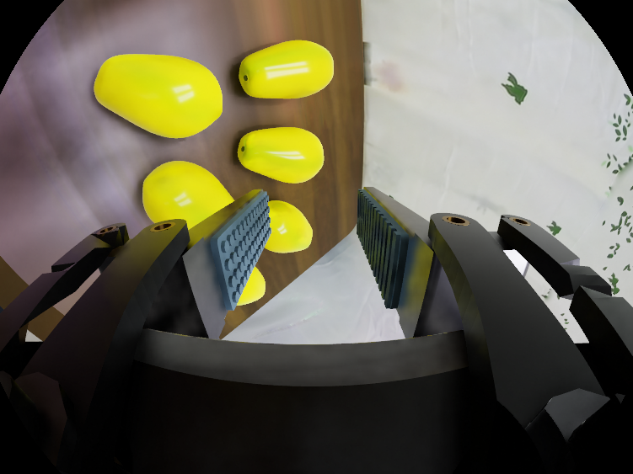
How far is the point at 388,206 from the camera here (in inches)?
2.89

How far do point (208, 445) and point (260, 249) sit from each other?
0.083 m

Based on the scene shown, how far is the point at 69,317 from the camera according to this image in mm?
15

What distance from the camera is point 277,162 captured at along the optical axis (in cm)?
24.2

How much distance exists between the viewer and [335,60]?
0.284 metres

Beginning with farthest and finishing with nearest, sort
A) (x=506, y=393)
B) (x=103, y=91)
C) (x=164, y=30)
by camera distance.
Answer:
(x=164, y=30)
(x=103, y=91)
(x=506, y=393)

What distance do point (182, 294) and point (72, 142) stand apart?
212 mm

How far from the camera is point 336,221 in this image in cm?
49.4

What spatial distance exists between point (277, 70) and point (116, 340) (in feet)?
0.766

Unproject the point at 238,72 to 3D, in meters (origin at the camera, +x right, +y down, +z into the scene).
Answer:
(-0.083, -0.174, 0.203)

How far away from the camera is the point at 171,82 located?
11.8 centimetres

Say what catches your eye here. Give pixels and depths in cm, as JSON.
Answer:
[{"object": "yellow papaya", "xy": [195, 93], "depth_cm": 13.3}]

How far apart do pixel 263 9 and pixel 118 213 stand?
0.264 m

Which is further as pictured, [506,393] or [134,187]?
[134,187]

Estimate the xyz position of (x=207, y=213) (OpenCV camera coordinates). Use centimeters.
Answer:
(-9.4, -2.1, 19.3)

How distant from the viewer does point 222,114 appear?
0.712 feet

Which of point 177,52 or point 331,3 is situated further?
point 331,3

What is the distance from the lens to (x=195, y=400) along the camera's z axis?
1.5cm
